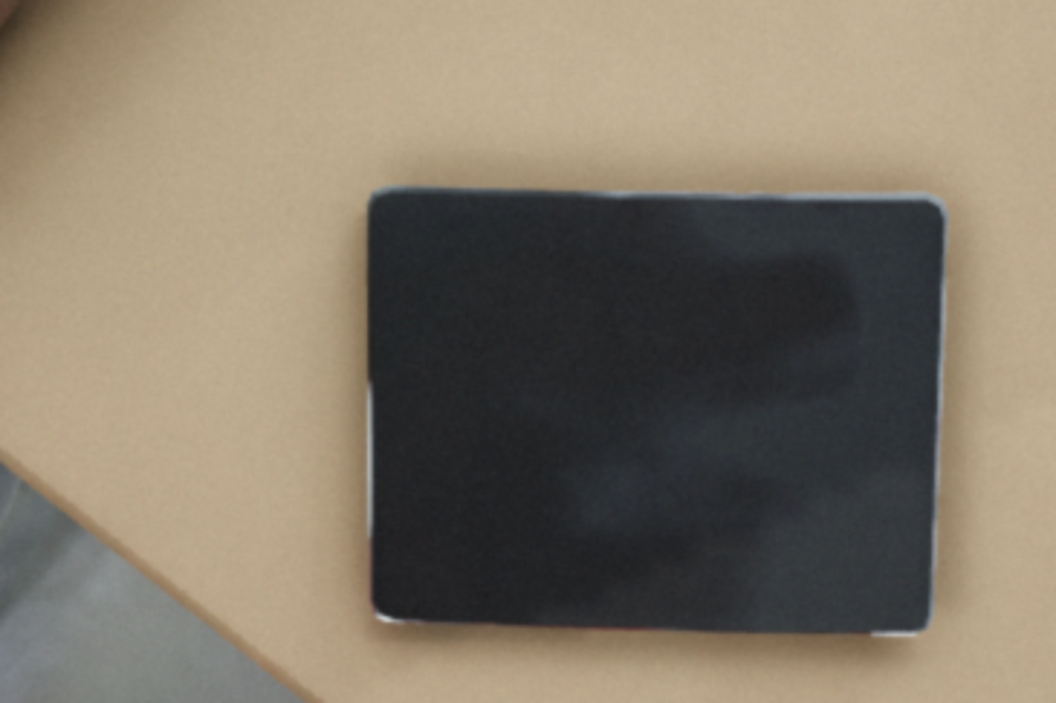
More than 0.2 meters wide: is that true of the black rectangular slab?

No.

distance from camera to the black rectangular slab? Report lengths in m. Digits only.

0.180

